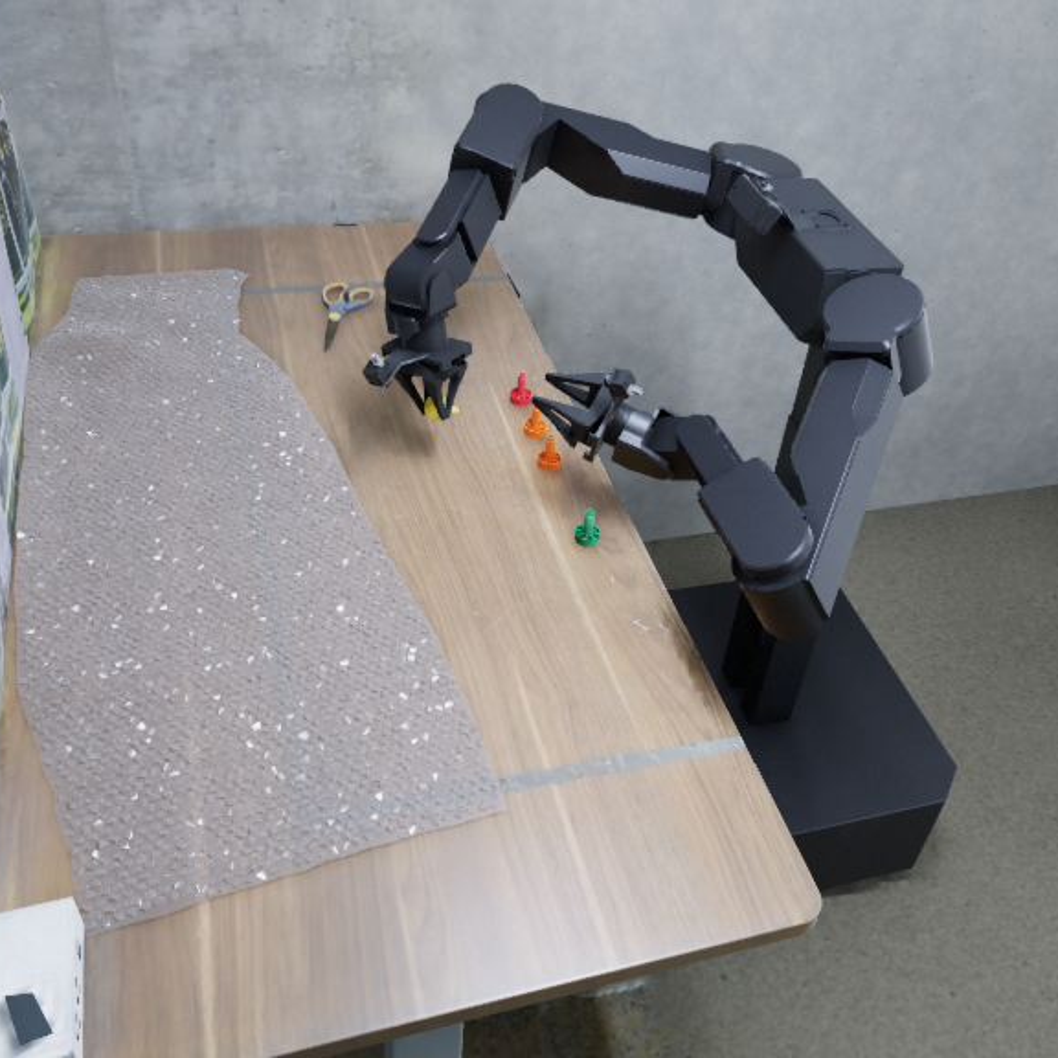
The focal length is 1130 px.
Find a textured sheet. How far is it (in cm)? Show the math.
Position in the image: (243, 693)
Endpoints: (16, 629), (371, 521)
Size in pixels = sqrt((371 - 16)^2 + (629 - 521)^2) = 371 px
Actual size ≈ 41.2 cm
Distance = focal length * actual size / size in pixels = 1130 * 41.2 / 371 = 125.5 cm
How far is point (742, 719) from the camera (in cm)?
207.8
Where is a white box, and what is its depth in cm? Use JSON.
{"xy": [33, 989], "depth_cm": 89.8}
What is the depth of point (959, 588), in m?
2.83
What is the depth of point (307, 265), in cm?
191.7
